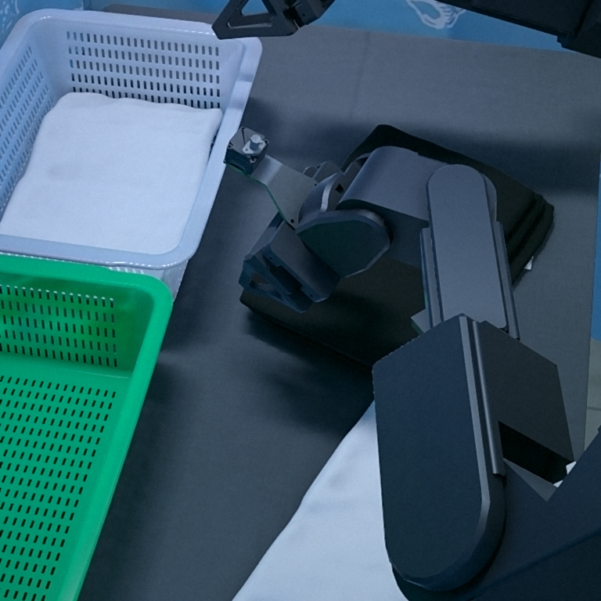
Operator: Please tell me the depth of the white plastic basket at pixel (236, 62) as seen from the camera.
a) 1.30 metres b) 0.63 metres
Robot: a
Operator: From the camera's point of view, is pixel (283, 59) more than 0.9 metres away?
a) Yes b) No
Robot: a
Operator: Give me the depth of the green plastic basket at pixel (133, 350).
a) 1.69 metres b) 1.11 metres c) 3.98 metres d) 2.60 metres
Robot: b
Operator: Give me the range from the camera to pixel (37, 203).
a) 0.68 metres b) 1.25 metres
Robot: b
